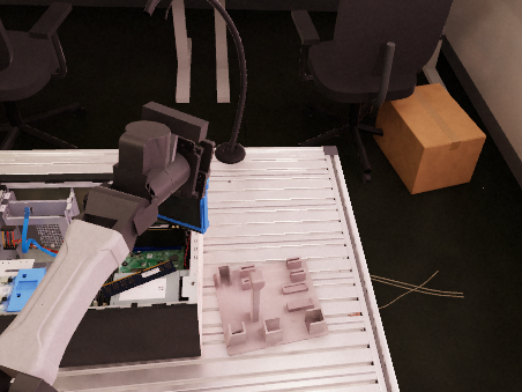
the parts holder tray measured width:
0.22 m
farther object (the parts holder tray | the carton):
The carton
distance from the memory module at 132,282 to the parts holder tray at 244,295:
0.27 m
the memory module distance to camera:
1.02 m
